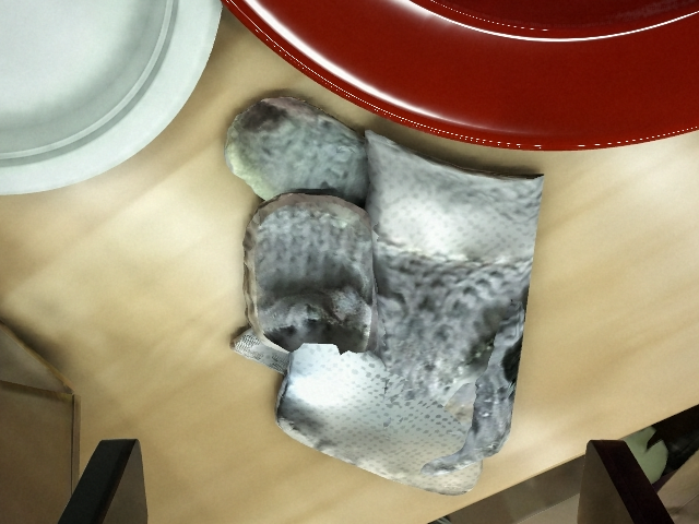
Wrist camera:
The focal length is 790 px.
What's the z-distance of the grey knitted cloth at (x=440, y=245) from the camera? Use cm. Round it.
=> 29
What distance separates the surface at (x=166, y=50) from the camera? Use cm. Round it.
=> 23
What is the depth value of the surface at (x=193, y=354)? Use cm. Round it.
=> 33
Can you measure the surface at (x=193, y=354) to the grey knitted cloth at (x=440, y=245)? Use cm. Round it.
=> 12
Depth to the surface at (x=551, y=379), please. Use cm. Round it.
=> 35
